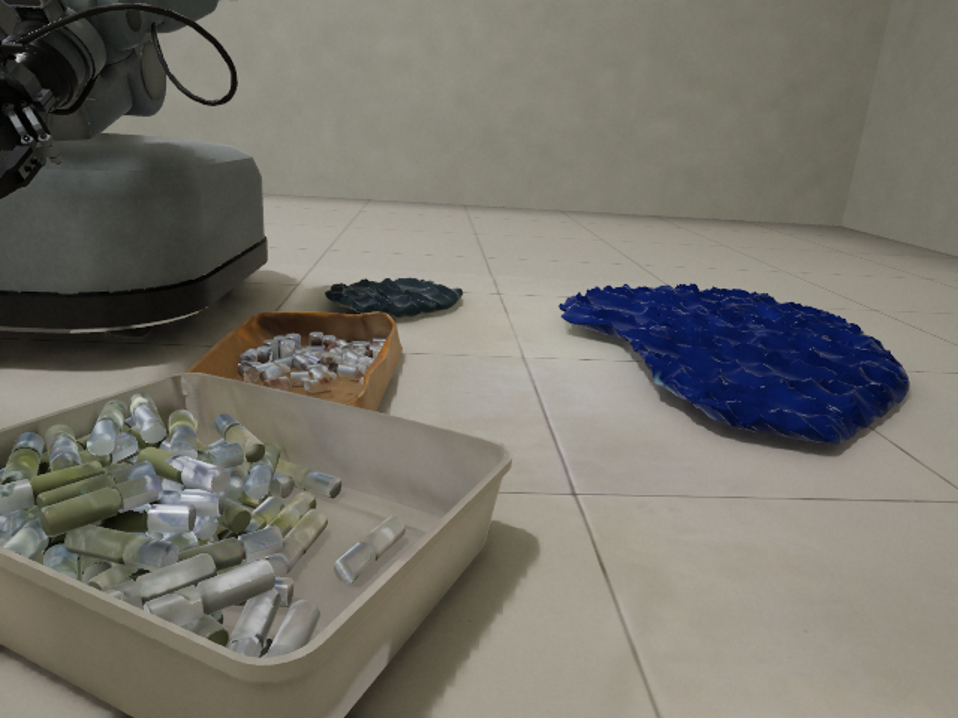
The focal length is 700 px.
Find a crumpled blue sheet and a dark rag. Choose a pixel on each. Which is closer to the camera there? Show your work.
Crumpled blue sheet: pixel (794, 361), depth ≈ 98.4 cm
Dark rag: pixel (422, 299), depth ≈ 123.2 cm
Comparison: 98.4 < 123.2
Answer: crumpled blue sheet
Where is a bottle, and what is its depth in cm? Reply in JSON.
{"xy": [108, 437], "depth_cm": 54.8}
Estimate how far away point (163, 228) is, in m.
0.894
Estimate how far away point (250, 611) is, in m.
0.420
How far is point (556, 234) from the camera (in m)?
2.313
